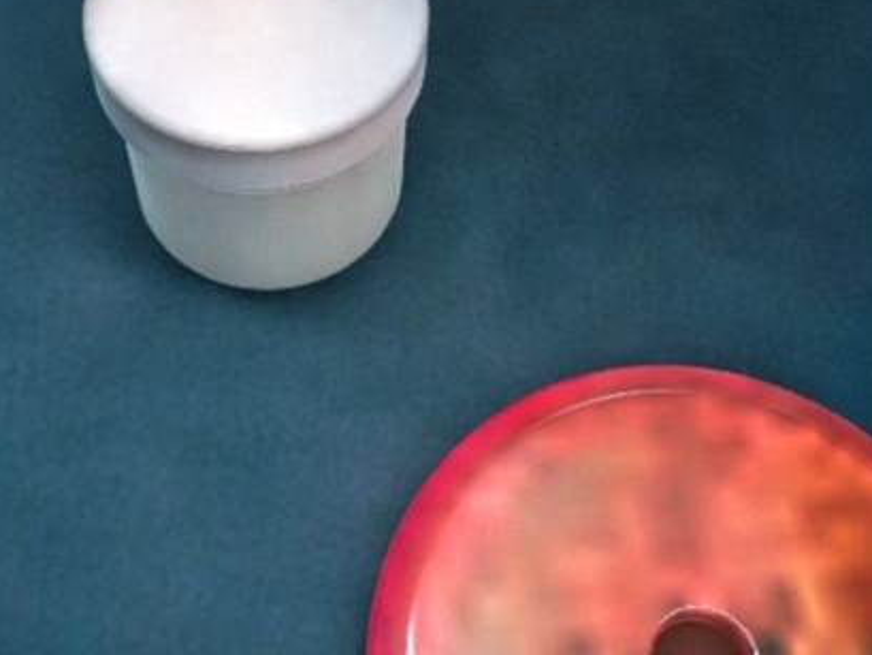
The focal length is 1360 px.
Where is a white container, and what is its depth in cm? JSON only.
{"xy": [224, 20], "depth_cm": 20.4}
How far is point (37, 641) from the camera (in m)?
0.202
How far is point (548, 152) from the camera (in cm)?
25.5
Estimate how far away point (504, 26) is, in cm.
27.1
